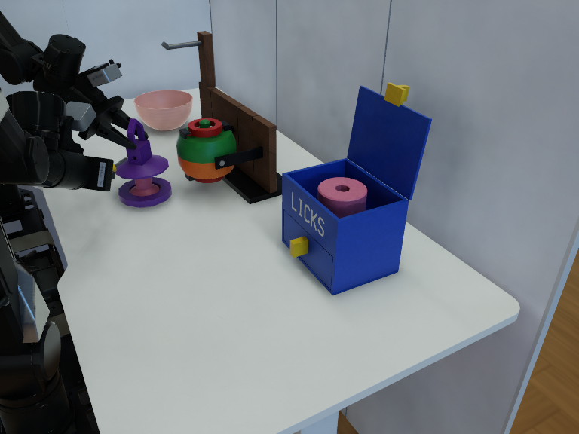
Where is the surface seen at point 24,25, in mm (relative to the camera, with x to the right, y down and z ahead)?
(-674, -486, 1321)

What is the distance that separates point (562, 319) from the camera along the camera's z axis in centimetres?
177.7

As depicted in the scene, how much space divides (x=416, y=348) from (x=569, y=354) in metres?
1.220

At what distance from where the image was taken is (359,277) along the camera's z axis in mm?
789

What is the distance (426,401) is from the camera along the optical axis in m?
1.075

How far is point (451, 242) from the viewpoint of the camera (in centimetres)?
88.4

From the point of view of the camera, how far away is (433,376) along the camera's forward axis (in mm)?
1030

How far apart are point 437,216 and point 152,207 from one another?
528mm

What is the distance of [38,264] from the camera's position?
1.034m

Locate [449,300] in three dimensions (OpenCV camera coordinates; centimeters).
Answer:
(23.9, 12.4, 77.3)

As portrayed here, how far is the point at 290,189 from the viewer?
2.682ft

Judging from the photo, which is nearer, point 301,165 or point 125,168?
point 125,168

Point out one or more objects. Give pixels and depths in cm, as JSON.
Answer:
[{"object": "ring", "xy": [193, 130], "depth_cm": 95.4}, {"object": "chest", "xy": [379, 239], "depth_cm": 76.9}, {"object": "pink flanged spool", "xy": [147, 188], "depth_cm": 100.6}, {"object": "wooden stand", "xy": [249, 133], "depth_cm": 102.6}, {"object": "pink bowl", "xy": [154, 107], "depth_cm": 136.4}, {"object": "cover", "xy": [138, 158], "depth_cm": 96.3}]

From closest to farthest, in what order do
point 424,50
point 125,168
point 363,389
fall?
point 363,389
point 424,50
point 125,168

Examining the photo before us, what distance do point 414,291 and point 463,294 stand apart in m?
0.073

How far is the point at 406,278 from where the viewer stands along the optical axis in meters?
0.817

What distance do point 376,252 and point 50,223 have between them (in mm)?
1194

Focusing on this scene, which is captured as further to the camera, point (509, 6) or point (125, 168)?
point (125, 168)
